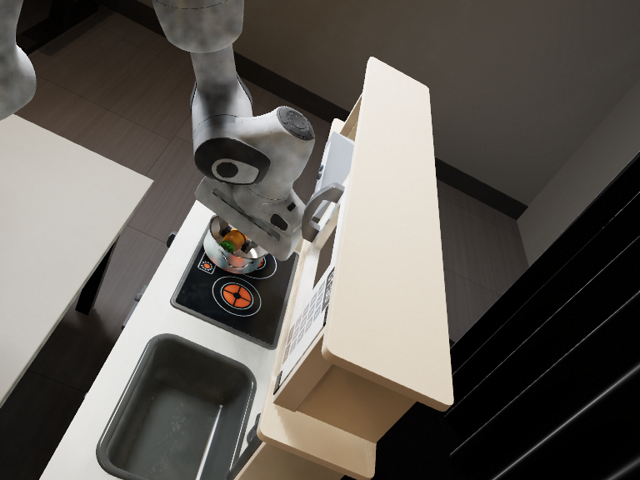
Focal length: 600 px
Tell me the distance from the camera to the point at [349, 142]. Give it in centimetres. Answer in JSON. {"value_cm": 98.1}
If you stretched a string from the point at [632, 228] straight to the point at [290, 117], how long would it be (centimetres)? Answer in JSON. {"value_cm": 104.6}
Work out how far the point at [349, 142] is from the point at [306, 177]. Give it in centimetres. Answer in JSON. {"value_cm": 159.9}
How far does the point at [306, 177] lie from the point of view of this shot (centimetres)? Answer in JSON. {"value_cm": 257.3}
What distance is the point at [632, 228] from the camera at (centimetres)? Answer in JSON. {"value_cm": 150.9}
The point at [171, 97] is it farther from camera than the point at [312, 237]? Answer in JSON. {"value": true}
